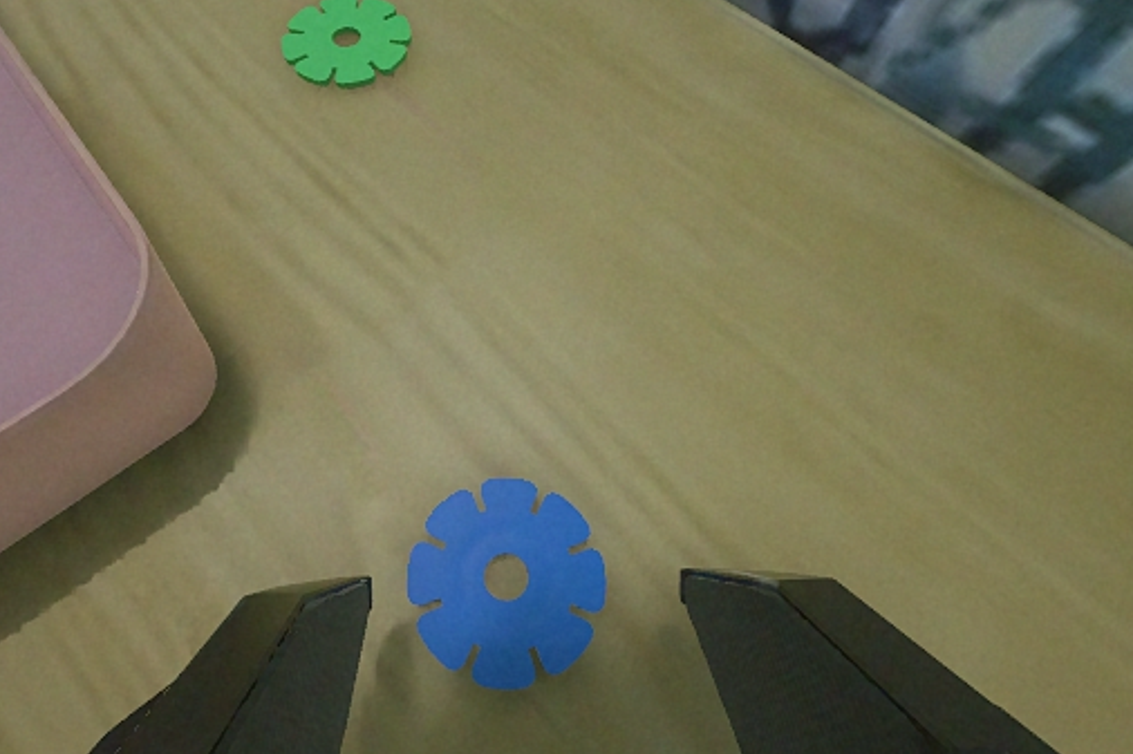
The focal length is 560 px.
Question: The blue snowflake block at (493, 533) — how wide is it in reality?
(1) 39 millimetres
(2) 14 millimetres
(3) 66 millimetres
(4) 23 millimetres
Answer: 1

Question: What's the depth to the green snowflake block at (375, 23)?
(1) 185 millimetres
(2) 317 millimetres
Answer: 1

Question: Where along the depth axis is the blue snowflake block at (493, 533), counting from the camera?
(1) 72 millimetres
(2) 122 millimetres
(3) 348 millimetres
(4) 206 millimetres
Answer: 2

Question: Estimate the distance from the camera to the pink storage tray.
(1) 155 millimetres
(2) 100 millimetres
Answer: 1

